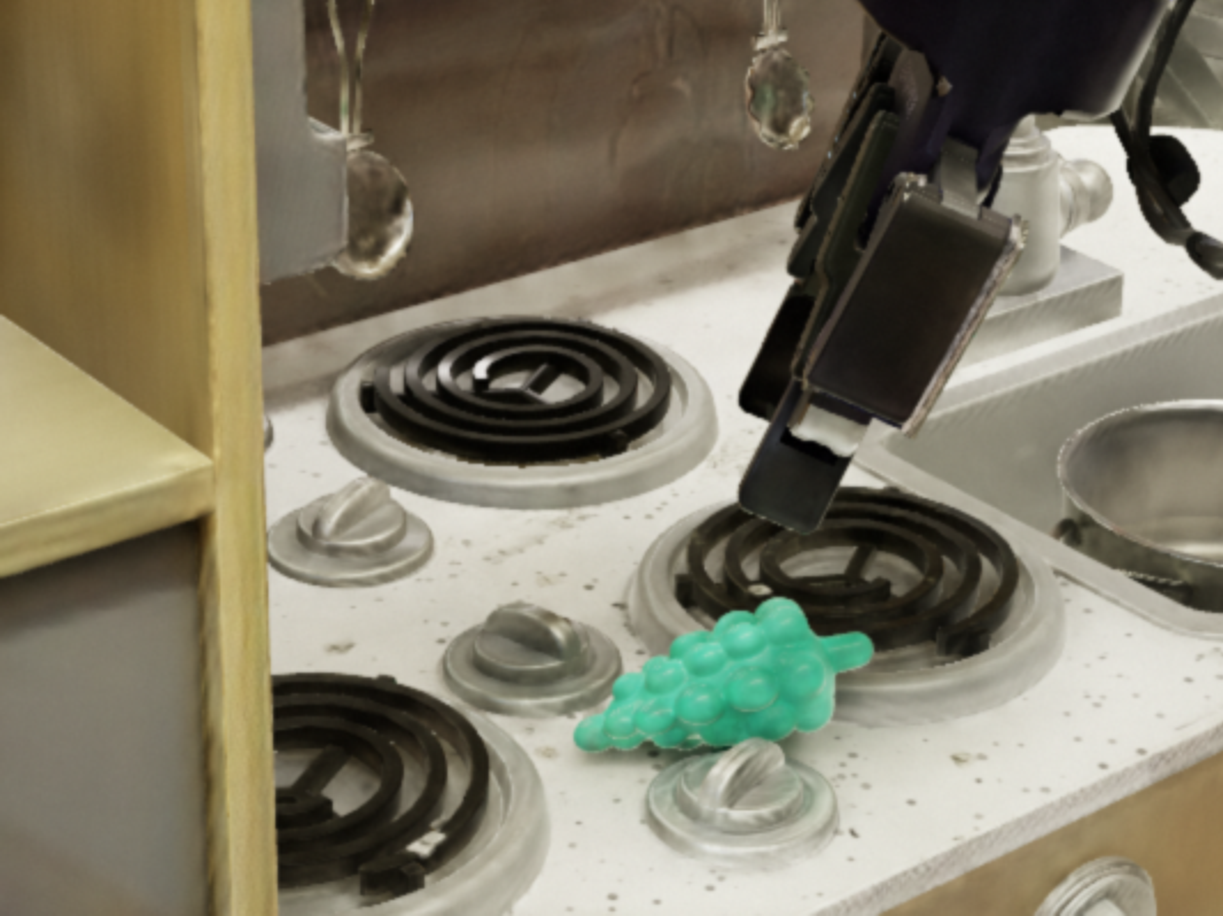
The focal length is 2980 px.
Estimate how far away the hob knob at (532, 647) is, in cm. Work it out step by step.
Actual size ≈ 3.4 cm
Endpoints: (482, 631), (585, 665)
Apparent size = sqrt((585 - 482)^2 + (665 - 631)^2) = 108 px
Depth = focal length * actual size / apparent size = 2980 * 3.4 / 108 = 93.8 cm
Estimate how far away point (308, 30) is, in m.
1.044
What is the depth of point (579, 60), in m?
1.130
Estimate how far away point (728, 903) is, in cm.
78.3
